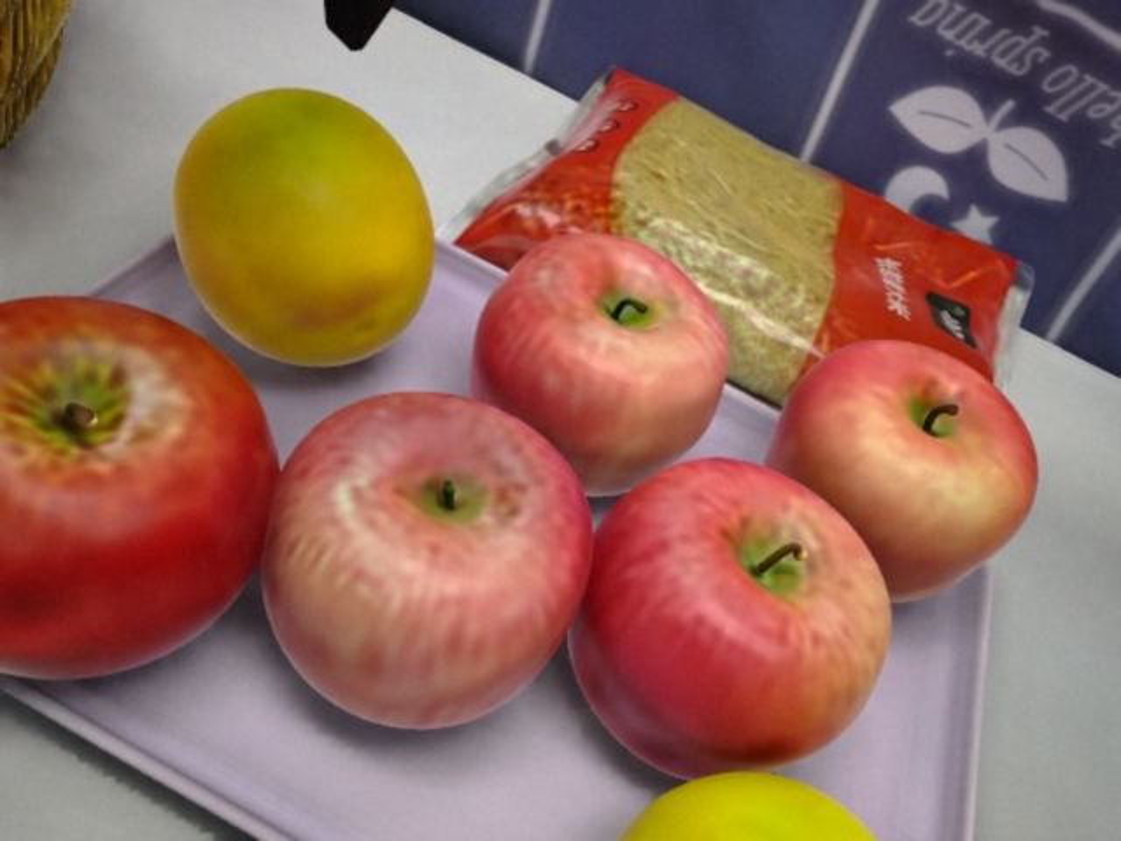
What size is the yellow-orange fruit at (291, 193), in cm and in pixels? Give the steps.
Actual size: about 8.5 cm
Edges: (257, 91), (348, 363)
Size in the image = sqrt((348 - 257)^2 + (363 - 91)^2) = 287 px
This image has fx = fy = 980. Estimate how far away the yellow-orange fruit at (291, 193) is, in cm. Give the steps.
Depth = focal length * actual size / size in the image = 980 * 8.5 / 287 = 29.0 cm
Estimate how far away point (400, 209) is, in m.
0.289
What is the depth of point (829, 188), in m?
0.462
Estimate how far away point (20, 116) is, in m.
0.356
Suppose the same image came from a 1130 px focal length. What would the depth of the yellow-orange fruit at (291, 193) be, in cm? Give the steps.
Depth = focal length * actual size / size in the image = 1130 * 8.5 / 287 = 33.5 cm
